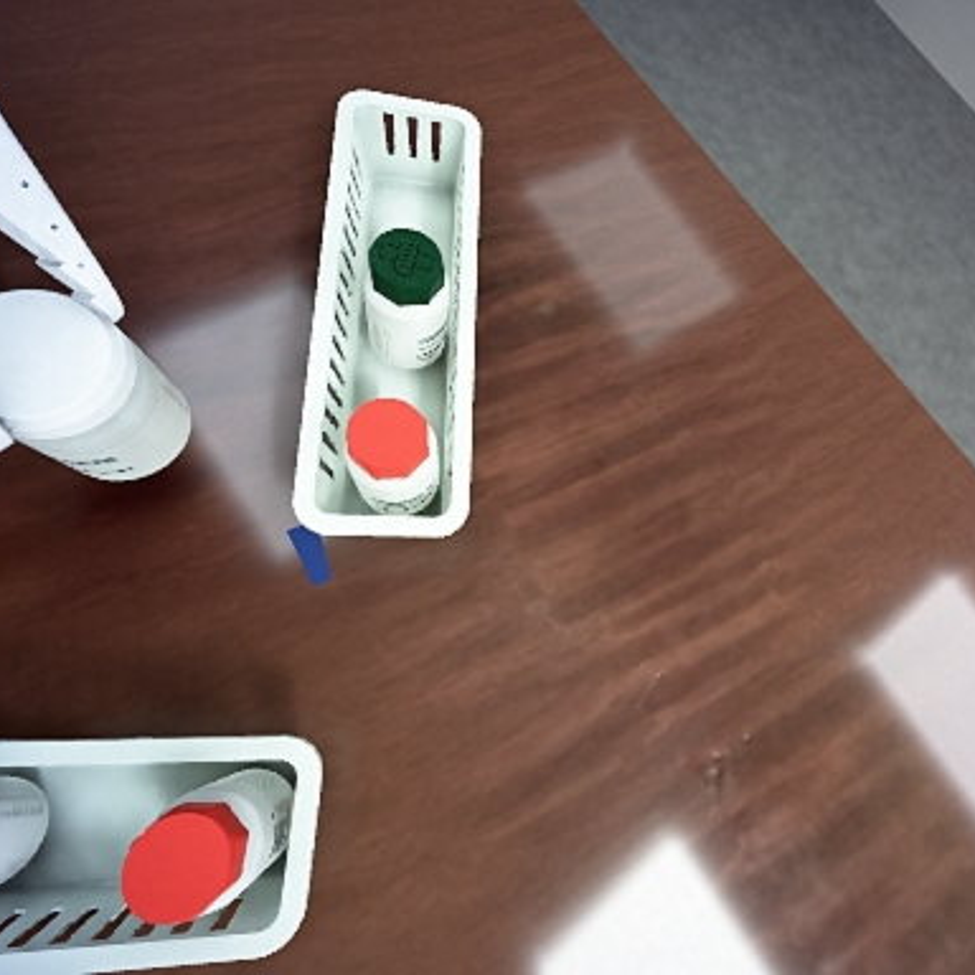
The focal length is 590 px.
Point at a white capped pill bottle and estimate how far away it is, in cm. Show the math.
Pixel: (34, 356)
Edge pixels: (28, 445), (109, 320)
Size in the image = √((109 - 28)² + (445 - 320)²) = 149 px
True size ≈ 4.3 cm
Depth = focal length × true size / size in the image = 590 × 4.3 / 149 = 17.0 cm
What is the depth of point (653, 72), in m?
1.576
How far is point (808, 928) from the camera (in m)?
0.332
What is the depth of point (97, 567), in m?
0.301
